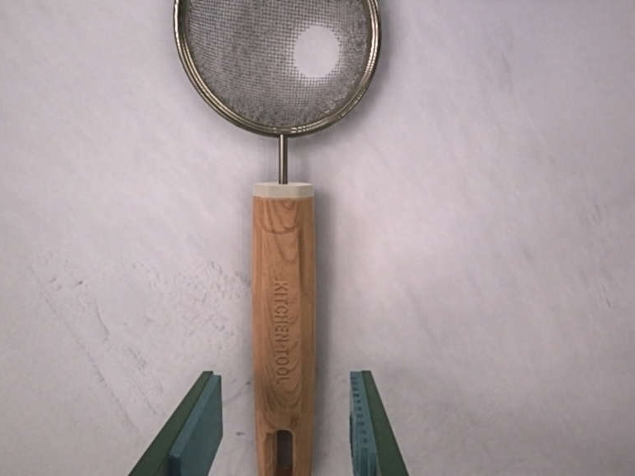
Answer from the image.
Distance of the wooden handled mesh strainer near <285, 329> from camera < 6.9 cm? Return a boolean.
False
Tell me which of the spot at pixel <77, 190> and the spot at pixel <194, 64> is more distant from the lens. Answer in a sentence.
I think the spot at pixel <77, 190>.
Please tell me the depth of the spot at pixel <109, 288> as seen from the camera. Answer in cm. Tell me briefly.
About 18.1 cm from the camera.
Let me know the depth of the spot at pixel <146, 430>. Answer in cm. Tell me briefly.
Close to 18.9 cm.
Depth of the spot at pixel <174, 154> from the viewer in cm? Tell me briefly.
Roughly 17.3 cm.
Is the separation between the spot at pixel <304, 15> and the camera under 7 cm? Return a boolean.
False
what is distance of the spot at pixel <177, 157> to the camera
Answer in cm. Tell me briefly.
17.3 cm from the camera.
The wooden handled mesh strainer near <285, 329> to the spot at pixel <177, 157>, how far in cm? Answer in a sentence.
I'd say 7.6 cm.
